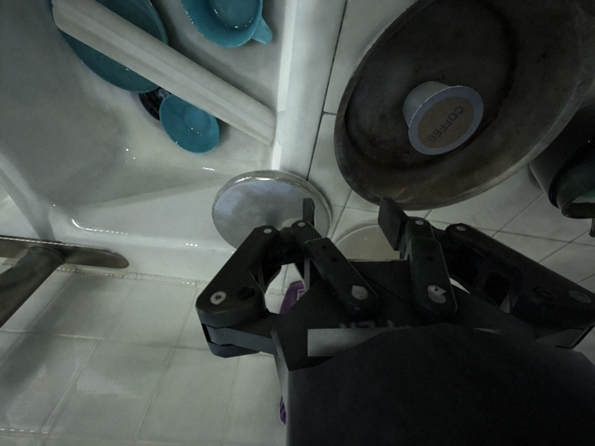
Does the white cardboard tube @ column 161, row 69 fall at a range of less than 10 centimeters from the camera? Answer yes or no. no
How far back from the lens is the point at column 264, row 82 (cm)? 36.0 centimeters
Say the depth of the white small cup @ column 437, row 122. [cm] 17.2 centimeters
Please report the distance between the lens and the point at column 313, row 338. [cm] 6.8 centimeters
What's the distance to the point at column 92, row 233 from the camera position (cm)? 37.2 centimeters
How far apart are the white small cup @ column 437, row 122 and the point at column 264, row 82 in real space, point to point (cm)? 28.5 centimeters
